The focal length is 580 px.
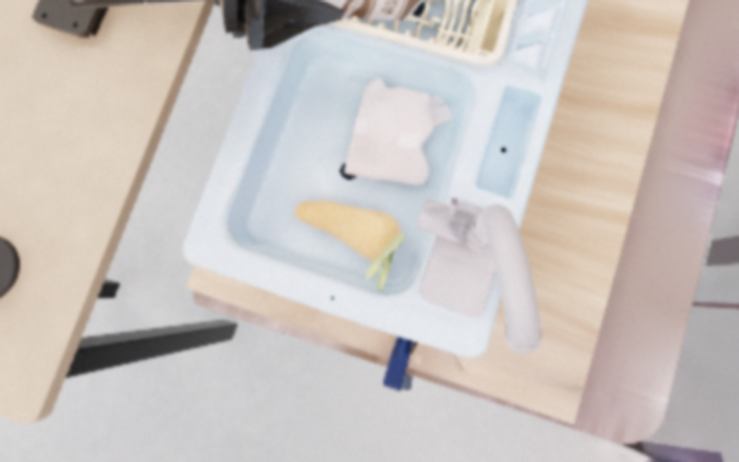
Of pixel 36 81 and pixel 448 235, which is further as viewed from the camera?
pixel 36 81

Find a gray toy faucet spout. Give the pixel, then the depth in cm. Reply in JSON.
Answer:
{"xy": [518, 315], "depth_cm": 31.4}

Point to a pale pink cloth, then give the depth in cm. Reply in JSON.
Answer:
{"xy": [402, 129], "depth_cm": 53.4}

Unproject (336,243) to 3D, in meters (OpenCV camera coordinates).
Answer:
(-0.030, 0.010, 0.545)

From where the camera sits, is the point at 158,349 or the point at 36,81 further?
the point at 158,349

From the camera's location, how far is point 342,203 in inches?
21.60

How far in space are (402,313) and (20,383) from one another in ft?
1.378

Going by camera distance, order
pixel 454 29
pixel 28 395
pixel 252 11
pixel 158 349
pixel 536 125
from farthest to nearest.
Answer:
pixel 158 349 > pixel 28 395 > pixel 454 29 > pixel 536 125 > pixel 252 11

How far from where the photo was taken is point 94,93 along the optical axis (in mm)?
653

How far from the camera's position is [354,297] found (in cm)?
48.3

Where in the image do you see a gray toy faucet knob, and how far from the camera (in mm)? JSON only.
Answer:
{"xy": [442, 215], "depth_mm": 429}

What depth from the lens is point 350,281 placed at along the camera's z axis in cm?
50.1

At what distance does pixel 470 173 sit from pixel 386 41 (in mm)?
140

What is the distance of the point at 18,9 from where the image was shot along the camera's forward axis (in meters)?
0.676

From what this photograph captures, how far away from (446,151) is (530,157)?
0.086 metres

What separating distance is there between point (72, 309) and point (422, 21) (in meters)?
0.466

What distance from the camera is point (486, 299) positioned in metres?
0.460

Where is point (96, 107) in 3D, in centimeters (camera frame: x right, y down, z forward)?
(-30.3, -13.9, 65.1)

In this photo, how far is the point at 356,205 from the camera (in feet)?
1.795

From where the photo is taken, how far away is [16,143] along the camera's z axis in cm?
65.7
